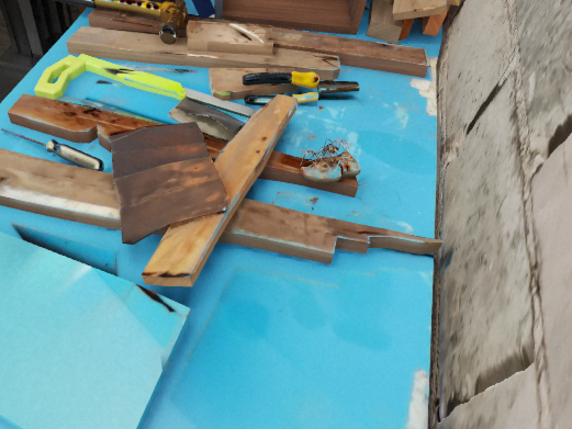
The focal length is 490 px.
### Could you estimate how far the wooden planks at (100, 43) is from the camera? Reply in plain English.
33.7 inches, roughly.

### farther from camera: the blue board at (0, 296) than the dark brown sheet at (166, 176)?
No.

### Guess how far pixel (425, 155) is from the lens. Reply in plain English.
Maybe 32.6 inches.

